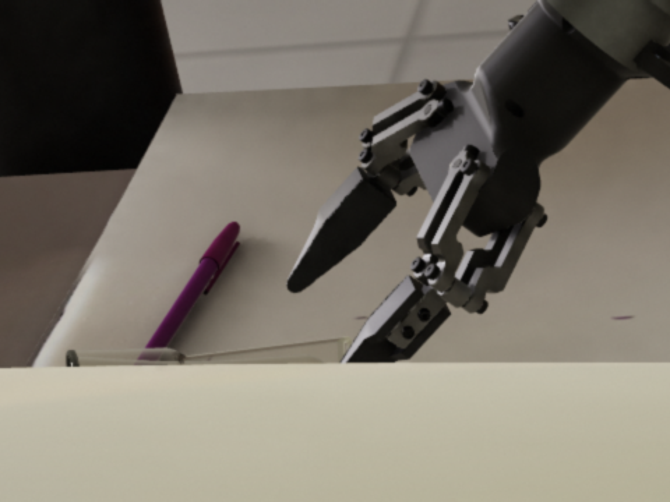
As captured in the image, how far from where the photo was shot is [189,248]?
1.519 m

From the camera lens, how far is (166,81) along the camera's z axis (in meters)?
1.728

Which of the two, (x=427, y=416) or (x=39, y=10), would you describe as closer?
(x=427, y=416)

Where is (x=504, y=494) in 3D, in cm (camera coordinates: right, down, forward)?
(4.1, 5.9, 74.2)

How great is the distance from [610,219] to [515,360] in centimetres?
12.2

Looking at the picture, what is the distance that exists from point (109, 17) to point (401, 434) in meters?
0.928

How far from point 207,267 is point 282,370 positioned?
2.104ft

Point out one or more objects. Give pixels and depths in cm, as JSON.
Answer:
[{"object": "purple pen", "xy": [165, 333], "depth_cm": 143.9}]

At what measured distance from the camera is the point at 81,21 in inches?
65.65

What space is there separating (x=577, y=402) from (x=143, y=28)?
949 mm

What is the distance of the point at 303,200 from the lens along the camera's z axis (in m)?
1.540

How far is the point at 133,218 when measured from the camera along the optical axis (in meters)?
1.555

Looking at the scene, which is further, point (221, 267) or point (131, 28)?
point (131, 28)

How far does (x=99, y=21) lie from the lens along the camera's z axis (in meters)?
1.673

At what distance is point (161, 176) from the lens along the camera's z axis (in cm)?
158.8

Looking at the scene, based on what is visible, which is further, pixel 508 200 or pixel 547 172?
pixel 547 172

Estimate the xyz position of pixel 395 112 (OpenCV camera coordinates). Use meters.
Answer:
(0.026, -0.059, 1.308)

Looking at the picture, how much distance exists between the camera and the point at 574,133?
1.255 metres
